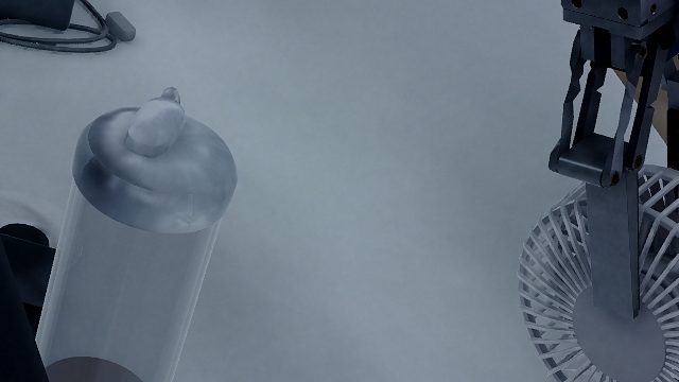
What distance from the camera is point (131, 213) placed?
0.973 m

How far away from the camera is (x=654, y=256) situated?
1018 millimetres

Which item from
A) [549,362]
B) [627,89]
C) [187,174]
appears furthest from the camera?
[549,362]

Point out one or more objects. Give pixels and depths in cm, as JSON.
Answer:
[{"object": "thin adapter cord", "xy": [12, 39], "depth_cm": 133.3}]

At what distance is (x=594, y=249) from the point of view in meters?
0.980

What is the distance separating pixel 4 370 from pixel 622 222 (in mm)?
346

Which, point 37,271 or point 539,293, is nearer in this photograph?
point 539,293

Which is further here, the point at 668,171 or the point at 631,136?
the point at 668,171

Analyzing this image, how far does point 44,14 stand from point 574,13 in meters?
0.514

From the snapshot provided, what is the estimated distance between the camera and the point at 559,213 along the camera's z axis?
101.3cm

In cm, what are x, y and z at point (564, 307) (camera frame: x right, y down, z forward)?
(10.6, 5.5, 102.4)

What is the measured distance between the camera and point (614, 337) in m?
1.008

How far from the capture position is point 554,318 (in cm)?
103.4

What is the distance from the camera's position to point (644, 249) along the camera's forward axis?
3.213ft

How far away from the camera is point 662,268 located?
3.310 ft

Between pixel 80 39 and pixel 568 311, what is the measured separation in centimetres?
45.1

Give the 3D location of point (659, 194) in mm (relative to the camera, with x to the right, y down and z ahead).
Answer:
(145, 2, 986)

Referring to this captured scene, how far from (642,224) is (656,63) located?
0.364 feet
